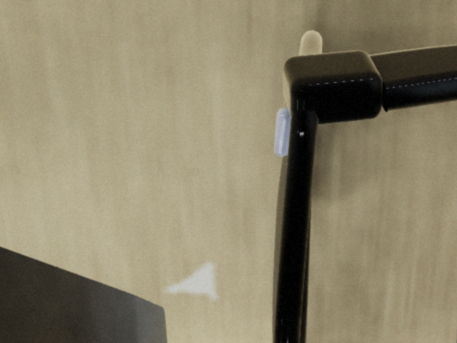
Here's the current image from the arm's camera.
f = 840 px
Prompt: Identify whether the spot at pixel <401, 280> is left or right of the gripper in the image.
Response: Right.

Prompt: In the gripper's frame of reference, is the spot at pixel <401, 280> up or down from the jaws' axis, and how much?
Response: Down by 29mm.

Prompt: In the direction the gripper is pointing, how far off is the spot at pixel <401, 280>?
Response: 52mm.

